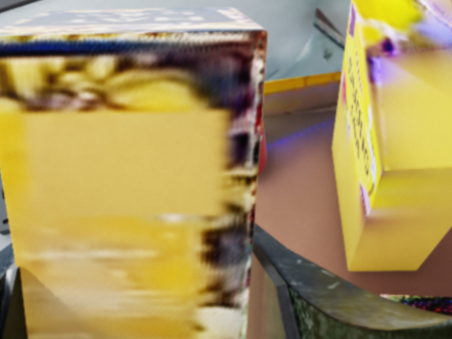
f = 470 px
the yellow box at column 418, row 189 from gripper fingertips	15 cm
